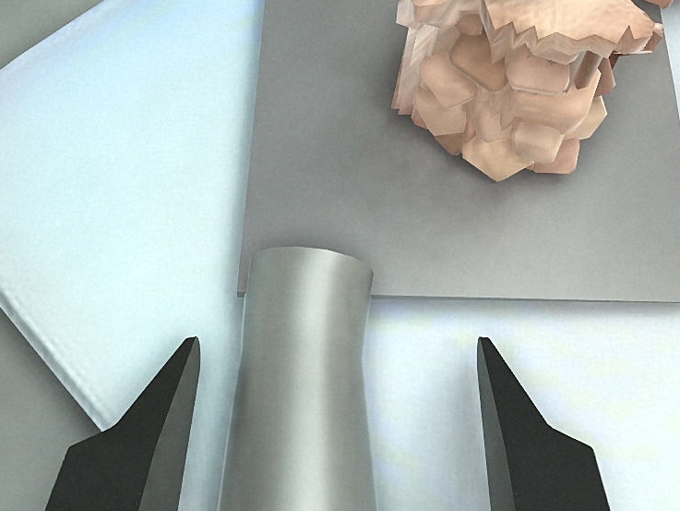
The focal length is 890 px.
Operator: At what distance from the camera does point <627, 251> appear?
Robot: 171 mm
Operator: Given 300 mm, is point <285, 332> nearer the camera than that? Reply YES or NO.
Robot: YES
Operator: Of point <96, 238> and point <334, 358>, which has the smaller depth?
Robot: point <334, 358>
Operator: Can you measure point <285, 332> to point <627, 251>?
Robot: 69 mm
Operator: Estimate how far from the lens point <340, 155> is.
Robot: 178 mm
Operator: Estimate the camera's range to point <230, 340>.
Robot: 170 mm
Operator: Please tell me the depth of point <644, 313> as seen from the camera.
Robot: 171 mm
